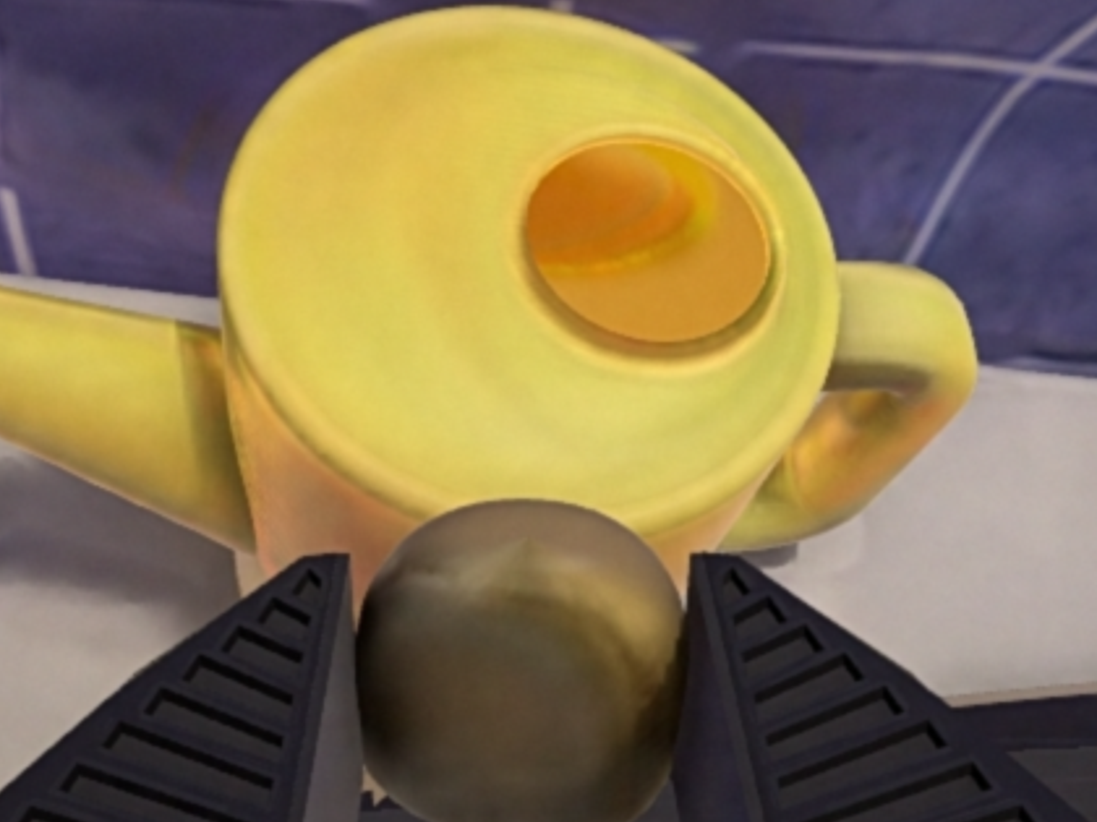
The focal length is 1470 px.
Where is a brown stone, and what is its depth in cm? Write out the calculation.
Pixel: (502, 726)
Opposite edges: (355, 671), (686, 671)
Span in the image = 686 - 355 = 331 px
Actual span ≈ 3.0 cm
Depth = focal length * actual span / span in the image = 1470 * 3.0 / 331 = 13.3 cm
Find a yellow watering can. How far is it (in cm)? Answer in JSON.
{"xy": [398, 249], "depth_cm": 22.1}
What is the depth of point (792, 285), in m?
0.232
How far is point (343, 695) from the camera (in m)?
0.129
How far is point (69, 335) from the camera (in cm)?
23.5
